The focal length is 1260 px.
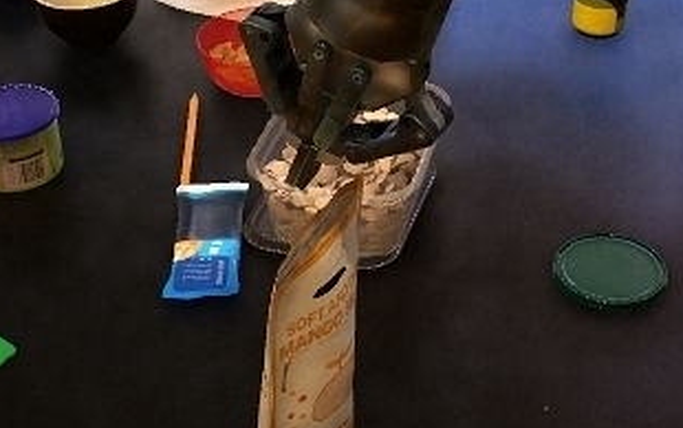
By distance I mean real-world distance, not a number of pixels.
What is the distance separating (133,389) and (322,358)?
0.608 feet

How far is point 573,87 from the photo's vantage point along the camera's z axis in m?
1.240

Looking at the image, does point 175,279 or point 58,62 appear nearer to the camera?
point 175,279

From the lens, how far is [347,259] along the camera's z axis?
790mm

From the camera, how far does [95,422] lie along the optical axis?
894 millimetres

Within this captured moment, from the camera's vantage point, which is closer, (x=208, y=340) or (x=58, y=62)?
(x=208, y=340)

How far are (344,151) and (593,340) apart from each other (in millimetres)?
344

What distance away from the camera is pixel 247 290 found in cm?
100.5

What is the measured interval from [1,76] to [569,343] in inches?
25.85

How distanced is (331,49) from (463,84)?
0.602m

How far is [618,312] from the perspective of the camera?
979mm

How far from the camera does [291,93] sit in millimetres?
709

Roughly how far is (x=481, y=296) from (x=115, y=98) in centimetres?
45.0

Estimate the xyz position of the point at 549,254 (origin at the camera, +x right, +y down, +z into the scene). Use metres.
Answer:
(0.169, 0.033, 1.035)

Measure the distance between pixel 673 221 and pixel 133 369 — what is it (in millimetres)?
465

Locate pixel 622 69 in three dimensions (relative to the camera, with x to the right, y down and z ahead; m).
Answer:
(0.280, -0.144, 1.265)

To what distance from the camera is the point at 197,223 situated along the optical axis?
3.450 ft

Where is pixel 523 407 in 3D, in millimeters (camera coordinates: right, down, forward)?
(128, 136, 901)

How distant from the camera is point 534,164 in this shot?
1.137m

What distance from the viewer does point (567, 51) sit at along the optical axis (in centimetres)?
129.5
